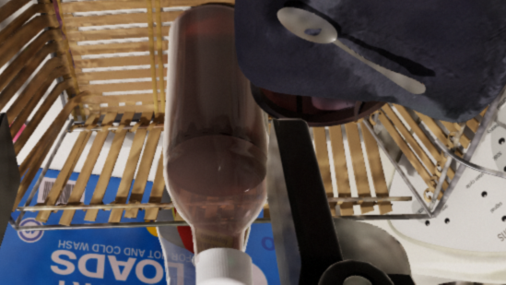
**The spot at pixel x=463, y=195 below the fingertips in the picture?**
Yes.

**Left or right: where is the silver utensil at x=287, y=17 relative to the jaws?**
Easy: right.

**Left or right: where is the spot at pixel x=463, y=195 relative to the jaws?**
Easy: right.

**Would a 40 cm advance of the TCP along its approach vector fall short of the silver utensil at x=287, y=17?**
no

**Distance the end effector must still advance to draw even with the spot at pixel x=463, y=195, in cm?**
Around 21.9 cm forward.

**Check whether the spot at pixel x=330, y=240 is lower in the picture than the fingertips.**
Yes.

